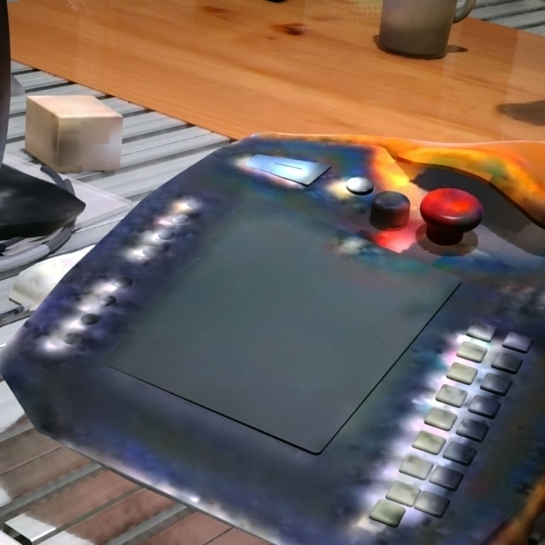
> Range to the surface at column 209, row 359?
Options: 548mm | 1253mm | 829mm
548mm
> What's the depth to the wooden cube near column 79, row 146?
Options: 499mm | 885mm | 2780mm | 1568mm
885mm
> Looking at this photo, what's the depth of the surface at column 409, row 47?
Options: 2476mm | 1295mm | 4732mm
1295mm
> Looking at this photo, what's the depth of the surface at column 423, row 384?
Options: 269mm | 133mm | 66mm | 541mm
541mm
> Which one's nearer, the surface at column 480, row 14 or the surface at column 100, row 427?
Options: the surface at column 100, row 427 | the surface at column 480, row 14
the surface at column 100, row 427
